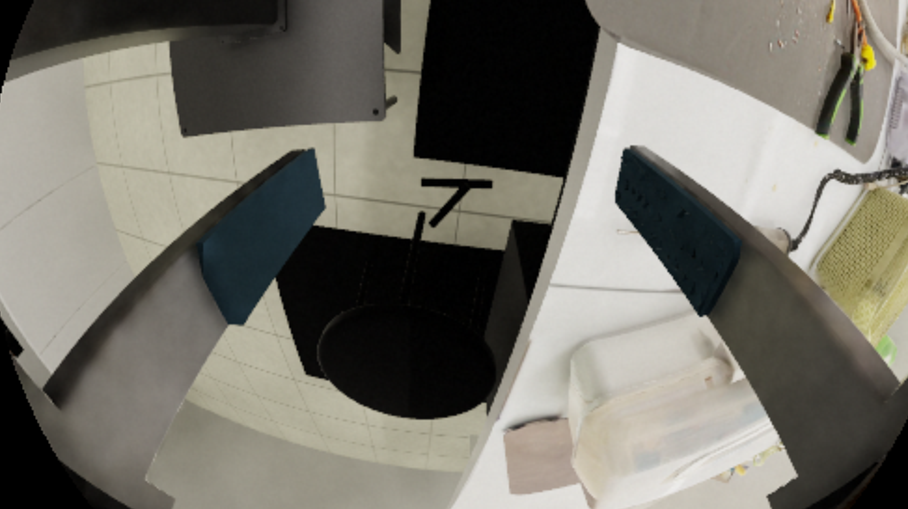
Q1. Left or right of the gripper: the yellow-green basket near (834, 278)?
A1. right

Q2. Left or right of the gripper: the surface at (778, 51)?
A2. right

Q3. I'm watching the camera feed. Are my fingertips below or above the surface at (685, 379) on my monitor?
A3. above

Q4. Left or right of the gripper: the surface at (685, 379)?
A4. right

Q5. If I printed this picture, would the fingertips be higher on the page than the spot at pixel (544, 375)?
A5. yes

